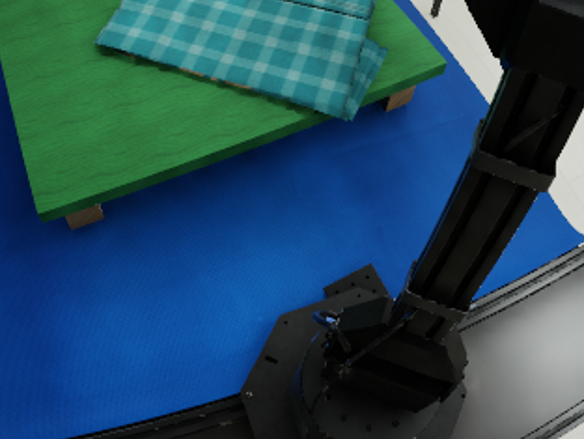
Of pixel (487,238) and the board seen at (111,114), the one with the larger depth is the board seen at (111,114).
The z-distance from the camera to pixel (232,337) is 60.6 cm.
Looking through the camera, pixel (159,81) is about 64.6 cm away.
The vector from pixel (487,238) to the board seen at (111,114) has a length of 44.0 cm.
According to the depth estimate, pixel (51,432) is 53.2 cm from the camera.
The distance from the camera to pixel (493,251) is 32.7 cm.
